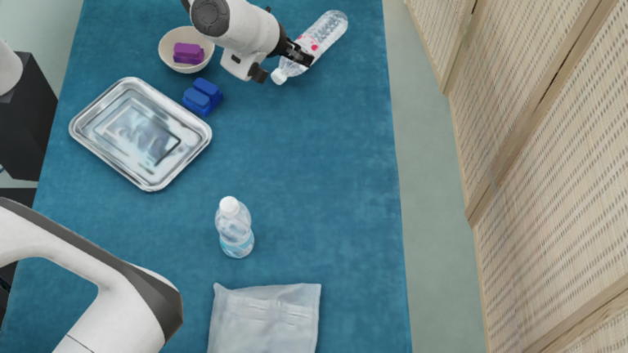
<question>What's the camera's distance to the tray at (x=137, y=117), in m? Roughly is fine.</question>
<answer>1.3 meters</answer>
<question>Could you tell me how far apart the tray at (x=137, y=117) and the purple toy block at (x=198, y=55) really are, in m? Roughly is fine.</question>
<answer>0.2 meters</answer>
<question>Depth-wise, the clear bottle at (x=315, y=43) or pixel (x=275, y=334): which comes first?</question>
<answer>Pixel (x=275, y=334)</answer>
